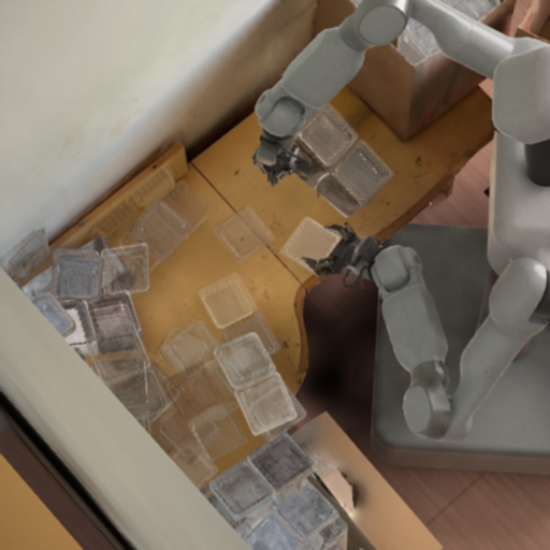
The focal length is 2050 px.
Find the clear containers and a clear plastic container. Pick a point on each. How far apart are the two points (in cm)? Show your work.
Clear containers: at (116, 343), depth ~ 429.7 cm
Clear plastic container: at (222, 301), depth ~ 447.5 cm
Offset across the image ~ 23.4 cm
Depth offset = 447.5 - 429.7 = 17.8 cm
Total distance = sqrt(offset across the image**2 + depth offset**2) = sqrt(23.4**2 + 17.8**2) = 29.4 cm
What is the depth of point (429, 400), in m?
3.99
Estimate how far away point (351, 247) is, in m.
4.34
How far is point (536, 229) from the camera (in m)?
3.84
